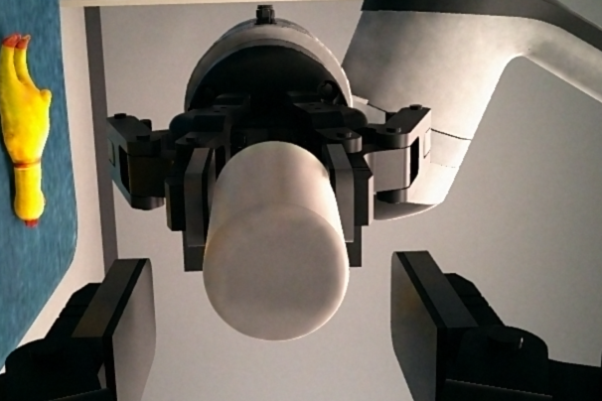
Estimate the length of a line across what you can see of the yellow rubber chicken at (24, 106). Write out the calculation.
True size ≈ 15.0 cm
Edge pixels: (20, 36), (32, 226)
Size in the image = √((32 − 20)² + (226 − 36)²) = 190 px
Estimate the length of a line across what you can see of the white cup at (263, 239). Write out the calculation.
True size ≈ 3.2 cm
Edge pixels: (207, 231), (346, 251)
Size in the image = √((346 − 207)² + (251 − 231)²) = 140 px
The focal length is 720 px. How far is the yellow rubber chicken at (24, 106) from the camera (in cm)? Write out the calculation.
Depth = focal length × true size ÷ size in the image = 720 × 15.0 ÷ 190 = 56.8 cm
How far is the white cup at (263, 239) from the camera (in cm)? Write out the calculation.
Depth = focal length × true size ÷ size in the image = 720 × 3.2 ÷ 140 = 16.5 cm
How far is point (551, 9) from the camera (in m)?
0.421
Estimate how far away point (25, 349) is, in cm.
10.8
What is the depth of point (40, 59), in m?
0.652
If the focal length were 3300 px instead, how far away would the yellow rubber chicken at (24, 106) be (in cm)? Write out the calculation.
Depth = focal length × true size ÷ size in the image = 3300 × 15.0 ÷ 190 = 260.5 cm
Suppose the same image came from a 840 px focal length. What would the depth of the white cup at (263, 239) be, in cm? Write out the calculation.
Depth = focal length × true size ÷ size in the image = 840 × 3.2 ÷ 140 = 19.2 cm
